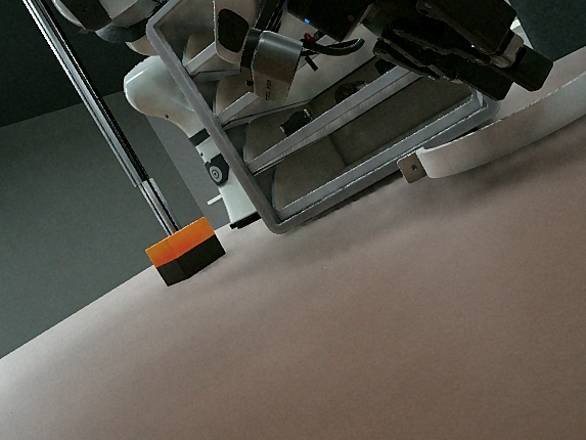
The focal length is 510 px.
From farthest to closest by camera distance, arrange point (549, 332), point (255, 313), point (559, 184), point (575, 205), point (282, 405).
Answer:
point (255, 313)
point (559, 184)
point (575, 205)
point (282, 405)
point (549, 332)

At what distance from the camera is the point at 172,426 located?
0.219 metres

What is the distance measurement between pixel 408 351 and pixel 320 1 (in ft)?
0.789

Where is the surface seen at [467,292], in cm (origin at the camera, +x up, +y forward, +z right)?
(-2.6, 18.7, 6.4)

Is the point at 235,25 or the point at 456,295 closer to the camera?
the point at 456,295

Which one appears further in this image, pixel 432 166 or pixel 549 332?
pixel 432 166

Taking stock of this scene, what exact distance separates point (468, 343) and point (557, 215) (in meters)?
0.088

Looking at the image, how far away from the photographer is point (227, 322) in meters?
0.342

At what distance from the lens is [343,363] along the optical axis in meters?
0.186

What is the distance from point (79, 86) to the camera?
64.10 inches

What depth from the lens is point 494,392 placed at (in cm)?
12.5

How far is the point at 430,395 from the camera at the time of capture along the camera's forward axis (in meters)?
0.139

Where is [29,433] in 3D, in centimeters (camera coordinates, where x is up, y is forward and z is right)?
(-14.7, 35.0, -18.2)

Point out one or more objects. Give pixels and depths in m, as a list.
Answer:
- white curved bracket [465, 159]: 0.384 m

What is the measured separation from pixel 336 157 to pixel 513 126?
0.529 metres

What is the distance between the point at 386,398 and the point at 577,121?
28.4 cm

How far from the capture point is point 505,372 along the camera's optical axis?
13.0 cm

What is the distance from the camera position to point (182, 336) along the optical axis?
0.379 metres
